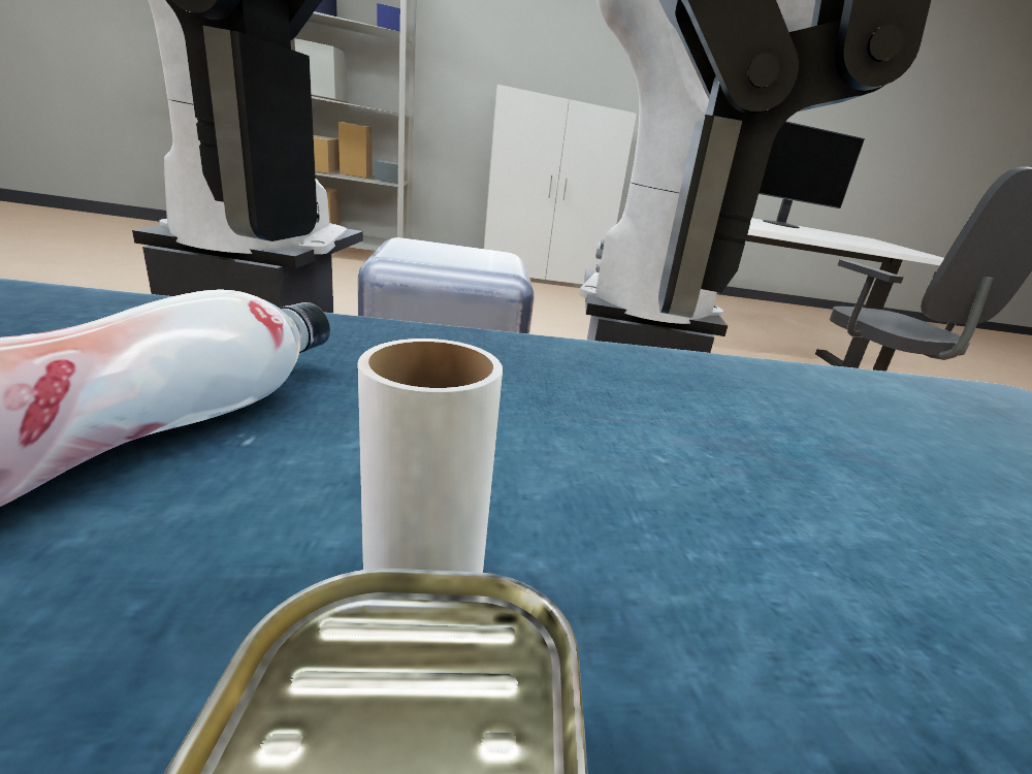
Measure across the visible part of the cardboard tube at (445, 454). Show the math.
Actual size: about 4.4 cm
Endpoints: (360, 453), (494, 456)
Size in the image = sqrt((494 - 360)^2 + (456 - 453)^2) = 134 px
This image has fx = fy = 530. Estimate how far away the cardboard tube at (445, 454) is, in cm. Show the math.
Distance = focal length * actual size / size in the image = 530 * 4.4 / 134 = 17.4 cm
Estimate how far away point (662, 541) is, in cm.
26.5
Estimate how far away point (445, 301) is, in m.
0.625
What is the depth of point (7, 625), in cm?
17.1
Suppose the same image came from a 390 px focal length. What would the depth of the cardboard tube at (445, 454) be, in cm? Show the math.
Distance = focal length * actual size / size in the image = 390 * 4.4 / 134 = 12.8 cm
